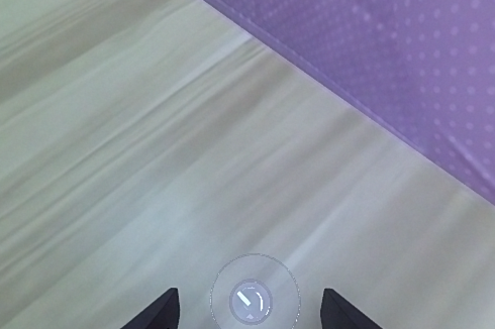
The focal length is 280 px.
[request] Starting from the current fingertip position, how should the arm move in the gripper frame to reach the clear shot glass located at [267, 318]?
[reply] Move the gripper 9 mm to the right, 27 mm down and 16 mm forward.
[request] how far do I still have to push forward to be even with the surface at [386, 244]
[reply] Something like 56 mm.
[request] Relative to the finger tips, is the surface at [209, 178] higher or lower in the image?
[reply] The surface at [209, 178] is higher in the image.
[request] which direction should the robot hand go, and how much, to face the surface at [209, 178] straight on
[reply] 26 mm to the left and 22 mm up should do it.
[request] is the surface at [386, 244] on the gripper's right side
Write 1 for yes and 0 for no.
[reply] 1
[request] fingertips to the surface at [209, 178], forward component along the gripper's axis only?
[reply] That'd be 84 mm.
